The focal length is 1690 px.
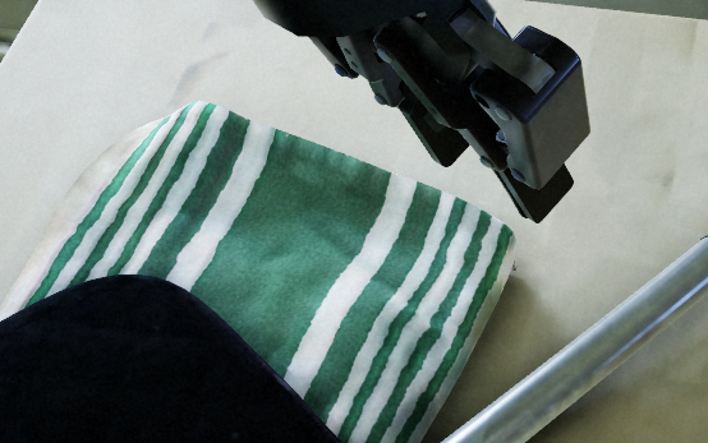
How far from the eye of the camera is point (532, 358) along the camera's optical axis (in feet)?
2.190

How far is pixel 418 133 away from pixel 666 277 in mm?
125

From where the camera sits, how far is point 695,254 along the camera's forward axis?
0.668 m

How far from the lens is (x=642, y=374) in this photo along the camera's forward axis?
2.160 feet

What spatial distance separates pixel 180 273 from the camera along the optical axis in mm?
689

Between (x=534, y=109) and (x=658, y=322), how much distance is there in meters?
0.188

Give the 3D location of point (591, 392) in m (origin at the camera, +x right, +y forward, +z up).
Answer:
(0.091, 0.653, -0.066)

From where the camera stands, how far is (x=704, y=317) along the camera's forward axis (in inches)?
26.67

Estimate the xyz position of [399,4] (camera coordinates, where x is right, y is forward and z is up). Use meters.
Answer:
(0.013, 0.487, 0.063)

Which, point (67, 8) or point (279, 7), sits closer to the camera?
point (279, 7)

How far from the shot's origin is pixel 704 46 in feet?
2.614

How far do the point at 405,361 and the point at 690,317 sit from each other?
12.1 centimetres

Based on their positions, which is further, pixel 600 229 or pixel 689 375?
pixel 600 229

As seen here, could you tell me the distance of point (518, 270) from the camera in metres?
0.701

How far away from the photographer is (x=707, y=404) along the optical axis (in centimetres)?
64.6

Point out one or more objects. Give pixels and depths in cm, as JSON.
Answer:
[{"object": "spatula", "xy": [552, 397], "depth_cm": 63.0}]

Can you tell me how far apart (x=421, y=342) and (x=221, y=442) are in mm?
89

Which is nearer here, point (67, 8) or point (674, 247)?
point (674, 247)
